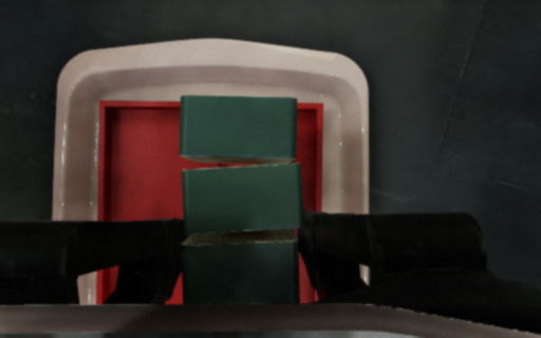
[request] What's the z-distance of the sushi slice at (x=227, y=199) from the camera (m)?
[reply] The depth of the sushi slice at (x=227, y=199) is 0.118 meters.
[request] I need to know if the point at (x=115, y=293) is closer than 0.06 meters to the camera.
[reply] Nope.
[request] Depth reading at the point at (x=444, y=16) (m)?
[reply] The depth at the point at (x=444, y=16) is 0.198 meters.
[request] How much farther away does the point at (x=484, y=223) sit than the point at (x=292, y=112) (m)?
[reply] Compared with the point at (x=292, y=112), the point at (x=484, y=223) is farther from the lens by 0.076 meters.
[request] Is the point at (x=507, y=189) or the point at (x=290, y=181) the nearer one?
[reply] Of the point at (x=507, y=189) and the point at (x=290, y=181), the camera is closer to the point at (x=290, y=181).
